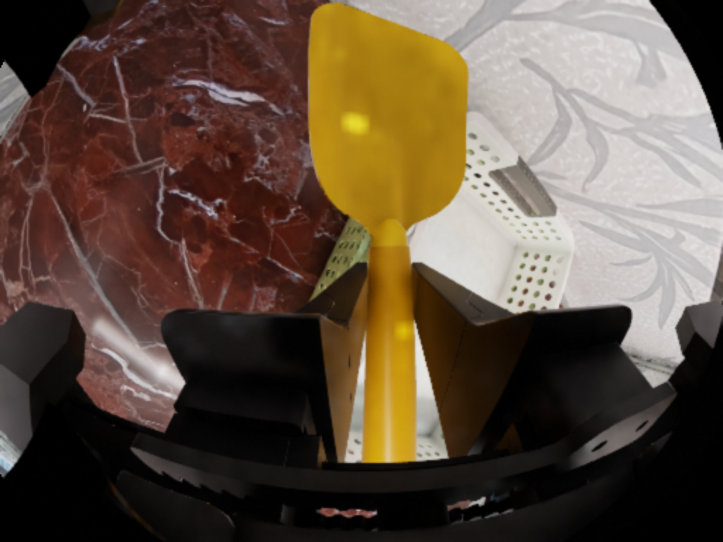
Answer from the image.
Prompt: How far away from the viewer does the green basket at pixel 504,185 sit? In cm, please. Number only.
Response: 23.2

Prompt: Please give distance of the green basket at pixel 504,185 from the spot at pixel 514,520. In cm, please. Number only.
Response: 26.7

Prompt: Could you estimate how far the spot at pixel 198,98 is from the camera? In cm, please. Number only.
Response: 21.0

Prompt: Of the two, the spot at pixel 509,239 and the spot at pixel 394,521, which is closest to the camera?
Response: spot at pixel 394,521

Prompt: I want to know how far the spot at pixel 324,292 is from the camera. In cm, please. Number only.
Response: 7.8

